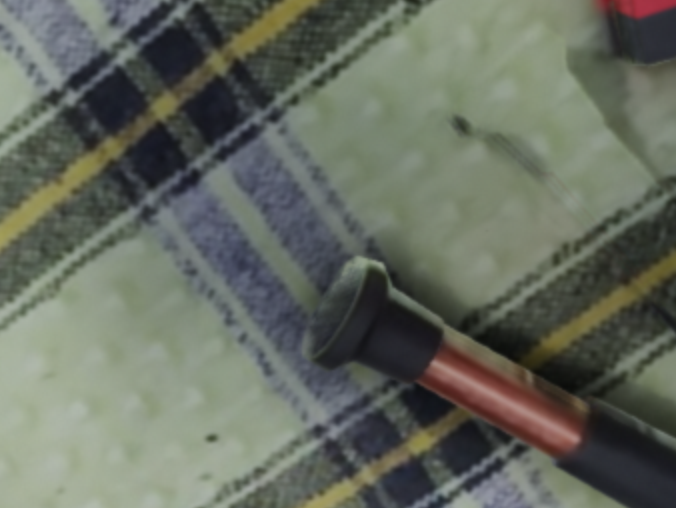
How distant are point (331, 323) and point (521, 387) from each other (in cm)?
3.2

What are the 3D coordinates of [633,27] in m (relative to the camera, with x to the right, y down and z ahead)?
(0.042, -0.032, 0.157)

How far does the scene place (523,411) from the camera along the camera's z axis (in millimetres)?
164

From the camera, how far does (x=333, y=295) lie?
0.535ft

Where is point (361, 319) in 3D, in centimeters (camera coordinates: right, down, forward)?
(0.3, 1.0, 15.4)

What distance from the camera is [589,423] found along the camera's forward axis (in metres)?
0.166

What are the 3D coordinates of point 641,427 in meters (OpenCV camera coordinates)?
(0.047, 0.028, 0.169)

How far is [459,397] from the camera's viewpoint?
163 millimetres

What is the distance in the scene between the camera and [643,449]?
0.547 feet

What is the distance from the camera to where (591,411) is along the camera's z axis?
0.549 feet

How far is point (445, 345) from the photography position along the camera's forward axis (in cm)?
16.1

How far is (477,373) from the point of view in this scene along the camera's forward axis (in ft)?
0.532

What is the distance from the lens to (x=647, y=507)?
0.169m
